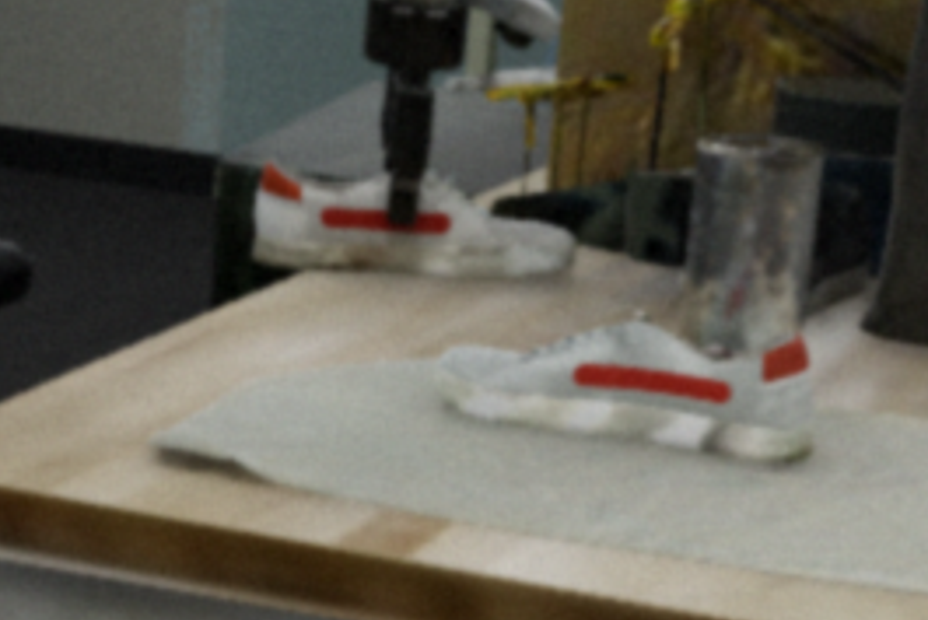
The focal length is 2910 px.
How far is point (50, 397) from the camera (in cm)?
177.4
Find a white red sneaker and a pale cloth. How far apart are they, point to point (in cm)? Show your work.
White red sneaker: at (446, 232), depth ≈ 217.7 cm
Pale cloth: at (288, 429), depth ≈ 173.2 cm
Gap in the image plane ≈ 17.6 cm
Depth gap = 217.7 − 173.2 = 44.5 cm
Total distance = √(gap in the image plane² + depth gap²) = √(17.6² + 44.5²) = 47.9 cm
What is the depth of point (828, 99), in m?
2.273
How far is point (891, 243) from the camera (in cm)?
208.4
